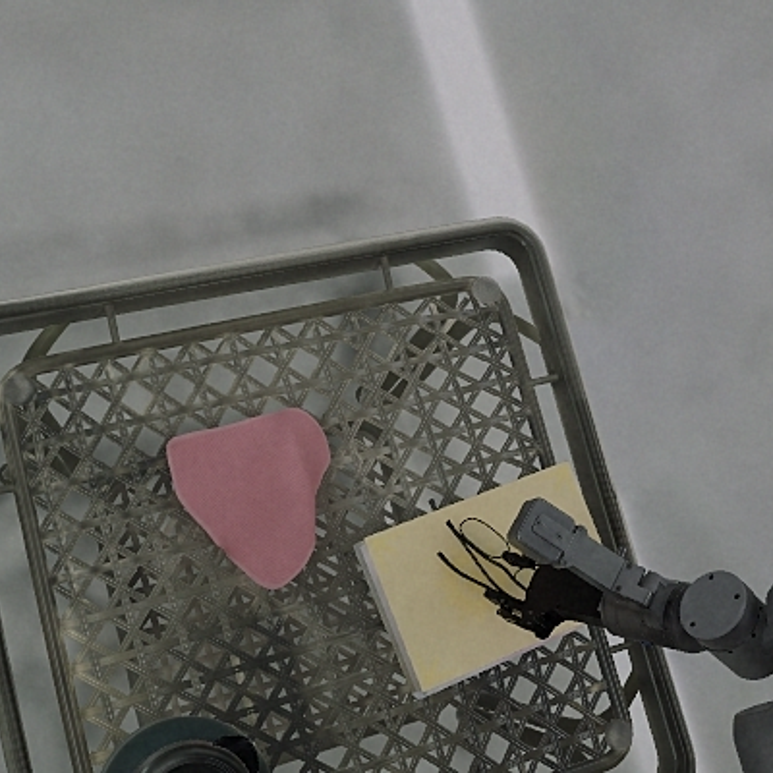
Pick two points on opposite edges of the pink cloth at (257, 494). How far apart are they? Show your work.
Real size ≈ 16.3 cm
Edge pixels: (239, 421), (281, 587)
Size in the image = sqrt((281 - 239)^2 + (587 - 421)^2) = 171 px
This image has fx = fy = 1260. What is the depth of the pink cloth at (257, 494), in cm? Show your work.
Distance from the camera = focal length * real size / size in the image = 1260 * 16.3 / 171 = 120.1 cm
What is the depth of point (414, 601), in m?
1.193
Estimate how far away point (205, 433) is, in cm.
120.8
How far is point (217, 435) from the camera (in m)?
1.209
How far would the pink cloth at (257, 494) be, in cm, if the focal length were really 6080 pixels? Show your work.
Distance from the camera = focal length * real size / size in the image = 6080 * 16.3 / 171 = 579.6 cm
